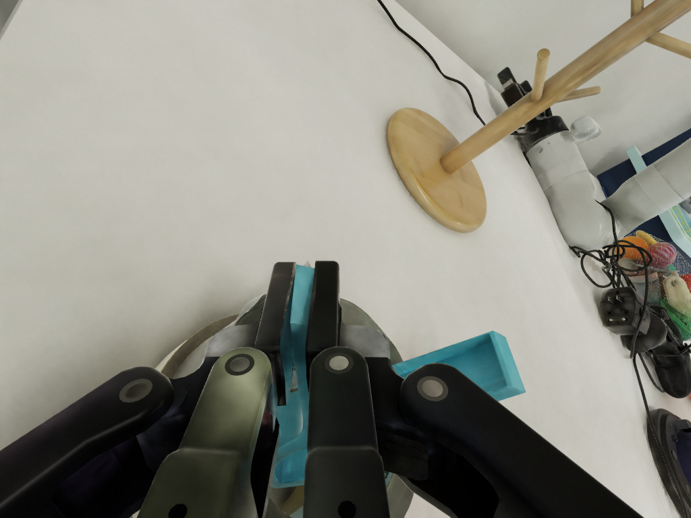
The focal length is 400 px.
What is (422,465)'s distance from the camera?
0.08m

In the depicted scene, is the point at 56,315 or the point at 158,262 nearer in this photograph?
the point at 56,315

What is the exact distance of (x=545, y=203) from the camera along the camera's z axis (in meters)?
0.69

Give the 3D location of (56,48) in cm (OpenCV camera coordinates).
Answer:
(-16.3, -11.9, 22.5)

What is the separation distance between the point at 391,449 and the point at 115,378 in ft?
0.18

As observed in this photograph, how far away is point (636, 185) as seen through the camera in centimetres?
60.1

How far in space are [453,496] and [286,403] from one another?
4.3 centimetres

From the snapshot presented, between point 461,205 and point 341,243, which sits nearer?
point 341,243

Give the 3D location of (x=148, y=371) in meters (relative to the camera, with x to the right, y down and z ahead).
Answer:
(-0.039, 0.023, 0.079)

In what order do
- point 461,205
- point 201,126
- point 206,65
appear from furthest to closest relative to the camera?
1. point 461,205
2. point 206,65
3. point 201,126

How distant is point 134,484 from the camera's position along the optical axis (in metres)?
0.08

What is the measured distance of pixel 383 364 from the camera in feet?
0.29

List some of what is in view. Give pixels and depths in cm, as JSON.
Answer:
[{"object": "black cable", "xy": [401, 31], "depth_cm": 57.9}, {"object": "black travel plug adapter", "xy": [615, 303], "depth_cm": 61.1}, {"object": "wooden stand", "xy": [432, 145], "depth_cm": 45.6}]

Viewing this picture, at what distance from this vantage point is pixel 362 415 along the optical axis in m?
0.07

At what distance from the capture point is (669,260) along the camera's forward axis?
0.80 m

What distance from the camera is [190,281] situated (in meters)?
0.22

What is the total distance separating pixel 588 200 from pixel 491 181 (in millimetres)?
197

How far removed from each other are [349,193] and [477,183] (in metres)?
0.22
